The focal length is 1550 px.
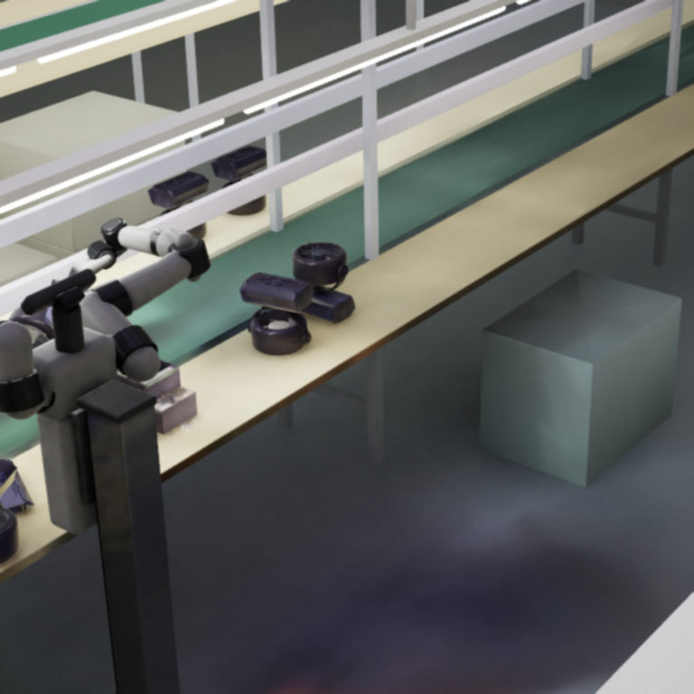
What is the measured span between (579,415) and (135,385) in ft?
5.408

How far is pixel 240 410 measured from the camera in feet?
13.319

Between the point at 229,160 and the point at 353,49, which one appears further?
the point at 229,160

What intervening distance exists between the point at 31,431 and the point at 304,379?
0.740 metres

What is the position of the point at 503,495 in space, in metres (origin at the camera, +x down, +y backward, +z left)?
(0.483, -5.049, -0.510)

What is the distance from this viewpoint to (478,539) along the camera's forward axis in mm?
4832

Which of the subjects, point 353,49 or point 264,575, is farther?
point 264,575

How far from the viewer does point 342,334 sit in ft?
14.567

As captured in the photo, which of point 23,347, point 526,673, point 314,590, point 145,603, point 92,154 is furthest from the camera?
point 314,590

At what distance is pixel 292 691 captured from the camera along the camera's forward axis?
4203 mm

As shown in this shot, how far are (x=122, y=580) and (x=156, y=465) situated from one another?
0.905 ft

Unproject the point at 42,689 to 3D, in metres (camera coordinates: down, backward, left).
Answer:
(0.934, -4.232, 0.828)

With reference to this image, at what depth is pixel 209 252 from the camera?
16.350ft

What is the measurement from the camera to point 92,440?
318.8 centimetres

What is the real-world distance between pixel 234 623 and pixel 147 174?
4.327ft

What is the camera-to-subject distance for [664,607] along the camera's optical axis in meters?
4.499

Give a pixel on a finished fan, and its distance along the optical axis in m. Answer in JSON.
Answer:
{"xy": [323, 256], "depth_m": 4.475}

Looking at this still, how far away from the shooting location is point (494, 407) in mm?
5190
